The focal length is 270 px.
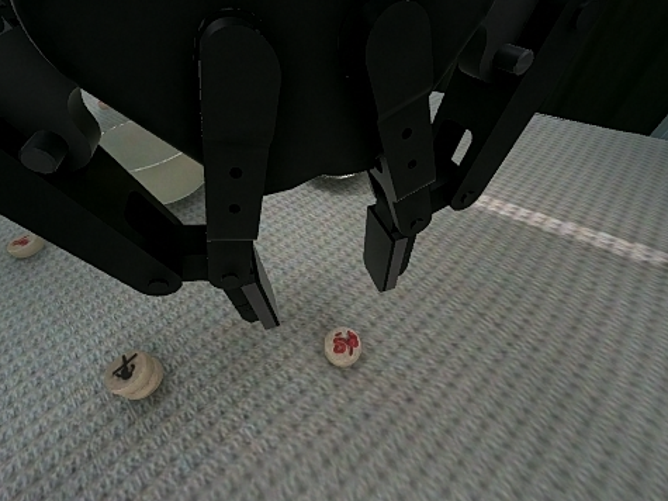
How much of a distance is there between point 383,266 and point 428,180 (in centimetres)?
4.8

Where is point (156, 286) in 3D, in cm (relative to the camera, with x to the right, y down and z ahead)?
(-4.9, 1.0, 7.3)

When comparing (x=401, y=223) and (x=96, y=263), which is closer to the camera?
(x=96, y=263)

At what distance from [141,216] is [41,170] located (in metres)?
0.033

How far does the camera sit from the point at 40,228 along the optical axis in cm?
5.4

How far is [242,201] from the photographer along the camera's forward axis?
2.35 inches

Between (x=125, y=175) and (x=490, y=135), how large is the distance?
10.1cm

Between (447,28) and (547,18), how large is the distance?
2.7 centimetres

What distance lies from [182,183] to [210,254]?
9.08 inches

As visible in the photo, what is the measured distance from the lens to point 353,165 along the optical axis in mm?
71

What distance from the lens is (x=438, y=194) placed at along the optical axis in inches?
3.78

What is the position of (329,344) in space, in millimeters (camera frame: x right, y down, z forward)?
(-3, 61, 175)

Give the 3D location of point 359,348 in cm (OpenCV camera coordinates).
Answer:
(1.6, 6.2, 17.3)

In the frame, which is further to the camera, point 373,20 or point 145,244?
point 145,244

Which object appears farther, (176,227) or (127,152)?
(127,152)

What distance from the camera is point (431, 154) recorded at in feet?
0.225

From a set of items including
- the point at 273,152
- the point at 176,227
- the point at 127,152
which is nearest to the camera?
the point at 273,152

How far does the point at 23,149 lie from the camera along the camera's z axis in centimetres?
4.4

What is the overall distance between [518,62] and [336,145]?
4.6 cm

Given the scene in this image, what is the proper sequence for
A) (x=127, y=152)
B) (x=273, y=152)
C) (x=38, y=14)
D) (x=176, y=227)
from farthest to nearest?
(x=127, y=152) > (x=176, y=227) > (x=273, y=152) > (x=38, y=14)

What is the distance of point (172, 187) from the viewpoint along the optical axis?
0.257 m

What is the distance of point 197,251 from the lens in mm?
80

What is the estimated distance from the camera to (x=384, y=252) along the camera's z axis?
109mm
